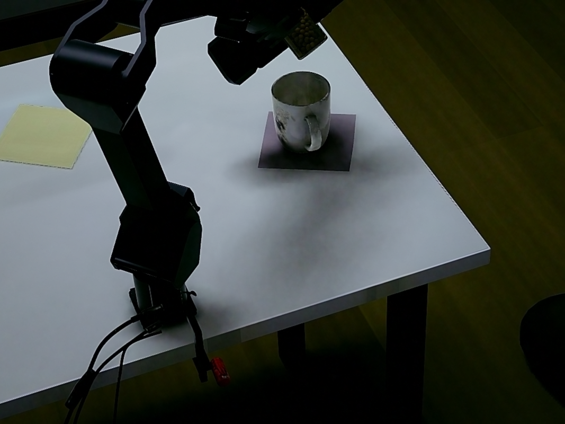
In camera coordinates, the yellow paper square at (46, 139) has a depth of 5.7ft.
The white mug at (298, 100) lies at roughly 5.6ft from the camera.
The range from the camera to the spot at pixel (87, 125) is 5.8ft.
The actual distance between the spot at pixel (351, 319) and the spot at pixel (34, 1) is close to 4.0ft.
